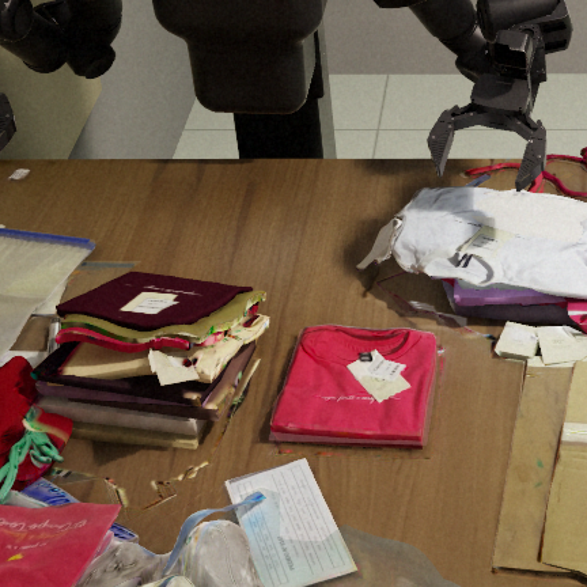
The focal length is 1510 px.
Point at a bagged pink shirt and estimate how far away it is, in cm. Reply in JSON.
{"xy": [390, 381], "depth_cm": 200.2}
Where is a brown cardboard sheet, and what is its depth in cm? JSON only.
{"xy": [545, 438], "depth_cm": 193.5}
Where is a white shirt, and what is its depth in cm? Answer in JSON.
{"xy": [517, 214], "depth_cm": 224.0}
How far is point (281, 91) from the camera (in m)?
2.379
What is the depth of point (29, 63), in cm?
243.2
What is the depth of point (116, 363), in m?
1.919
